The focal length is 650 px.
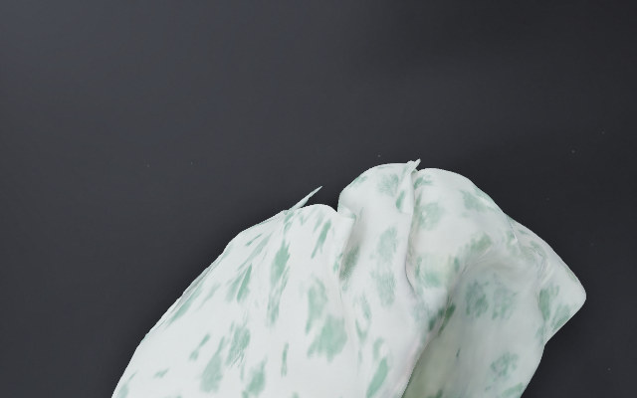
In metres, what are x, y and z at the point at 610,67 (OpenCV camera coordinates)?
(0.151, -0.068, 0.334)

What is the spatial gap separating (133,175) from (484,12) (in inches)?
8.13

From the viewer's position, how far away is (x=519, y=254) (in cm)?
21.1

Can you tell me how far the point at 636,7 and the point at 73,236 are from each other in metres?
0.317

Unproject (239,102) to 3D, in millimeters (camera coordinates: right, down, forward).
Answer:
(-42, -51, 341)

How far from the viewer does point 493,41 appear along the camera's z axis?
0.346 meters

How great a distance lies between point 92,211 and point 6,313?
6.1cm

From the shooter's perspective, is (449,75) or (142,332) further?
(449,75)

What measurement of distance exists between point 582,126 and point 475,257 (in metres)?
0.166

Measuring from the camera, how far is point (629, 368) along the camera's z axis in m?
0.274

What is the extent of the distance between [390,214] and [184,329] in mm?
106

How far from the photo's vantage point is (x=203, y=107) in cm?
34.1

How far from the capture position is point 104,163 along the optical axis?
0.332 meters

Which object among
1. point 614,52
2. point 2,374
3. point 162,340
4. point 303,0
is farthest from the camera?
point 303,0

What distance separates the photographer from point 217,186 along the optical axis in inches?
12.68

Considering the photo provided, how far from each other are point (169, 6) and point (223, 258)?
0.555ft

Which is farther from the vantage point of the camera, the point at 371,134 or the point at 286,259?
the point at 371,134

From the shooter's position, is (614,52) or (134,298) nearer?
(134,298)

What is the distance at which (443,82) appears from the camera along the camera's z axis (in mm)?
337

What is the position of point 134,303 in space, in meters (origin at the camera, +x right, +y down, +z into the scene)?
(-0.085, 0.049, 0.301)

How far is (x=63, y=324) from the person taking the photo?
0.980 ft

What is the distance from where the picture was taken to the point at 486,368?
8.80 inches

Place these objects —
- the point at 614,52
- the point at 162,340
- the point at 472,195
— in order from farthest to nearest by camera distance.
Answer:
1. the point at 614,52
2. the point at 162,340
3. the point at 472,195
